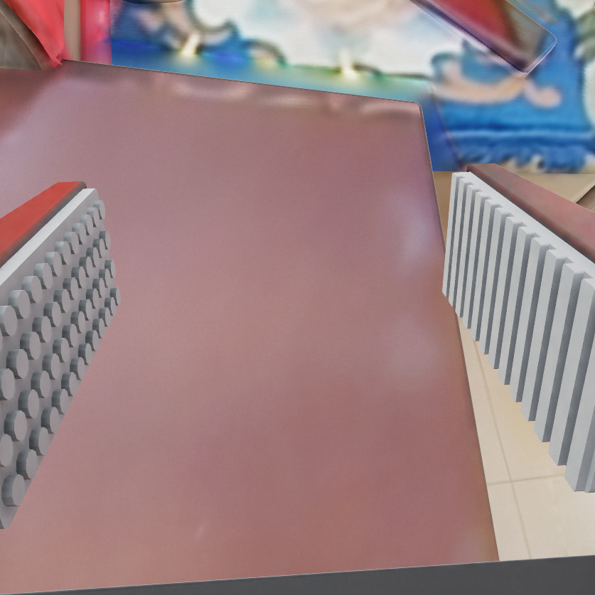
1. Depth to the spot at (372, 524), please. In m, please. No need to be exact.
About 0.35 m
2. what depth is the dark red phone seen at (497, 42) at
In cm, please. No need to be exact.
About 59 cm
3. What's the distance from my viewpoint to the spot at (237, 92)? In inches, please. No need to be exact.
About 18 in
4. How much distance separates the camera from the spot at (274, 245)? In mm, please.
About 414 mm
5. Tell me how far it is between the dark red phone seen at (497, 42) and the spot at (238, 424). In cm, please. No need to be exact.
About 46 cm
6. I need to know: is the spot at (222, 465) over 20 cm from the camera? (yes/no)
Yes
